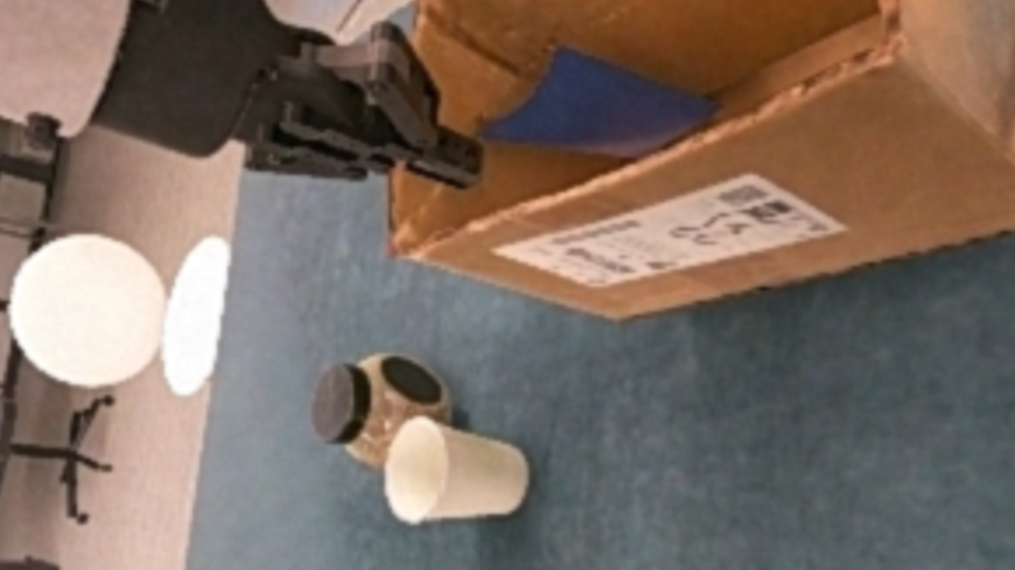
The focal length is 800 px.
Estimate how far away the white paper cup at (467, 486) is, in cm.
59.3
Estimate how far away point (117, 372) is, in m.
2.095
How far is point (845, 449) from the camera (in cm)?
42.0
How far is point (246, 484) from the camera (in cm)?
95.5
